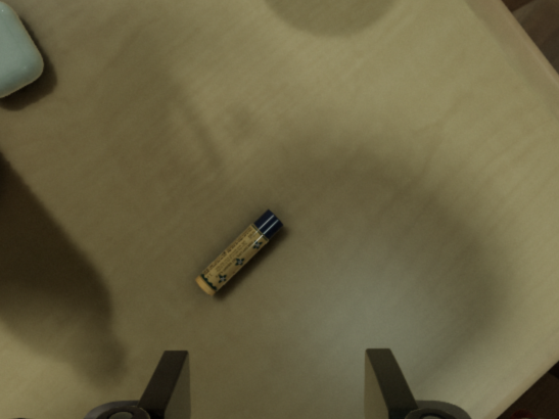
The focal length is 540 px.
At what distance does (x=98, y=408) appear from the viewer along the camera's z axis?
4.95 inches

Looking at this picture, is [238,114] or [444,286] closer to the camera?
[238,114]

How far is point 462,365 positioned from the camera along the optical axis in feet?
1.288

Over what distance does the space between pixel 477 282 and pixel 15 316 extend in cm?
32.0

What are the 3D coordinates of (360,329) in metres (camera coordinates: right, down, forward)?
(0.057, 0.085, 0.382)

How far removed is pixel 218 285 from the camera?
0.355m

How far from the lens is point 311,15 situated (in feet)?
1.187

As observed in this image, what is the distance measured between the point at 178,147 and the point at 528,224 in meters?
0.255

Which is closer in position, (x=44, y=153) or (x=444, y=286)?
(x=44, y=153)

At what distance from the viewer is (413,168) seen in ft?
1.238

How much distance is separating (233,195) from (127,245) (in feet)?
0.258

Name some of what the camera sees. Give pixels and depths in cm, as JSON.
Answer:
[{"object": "white earbud case", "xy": [12, 57], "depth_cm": 32.4}]

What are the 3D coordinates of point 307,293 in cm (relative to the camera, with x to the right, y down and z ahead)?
(1.9, 5.9, 37.6)

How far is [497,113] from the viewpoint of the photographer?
14.99 inches

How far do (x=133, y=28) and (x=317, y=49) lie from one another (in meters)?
0.122

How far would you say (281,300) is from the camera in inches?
14.75

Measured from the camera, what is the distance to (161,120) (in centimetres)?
35.7

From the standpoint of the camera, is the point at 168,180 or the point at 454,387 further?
the point at 454,387
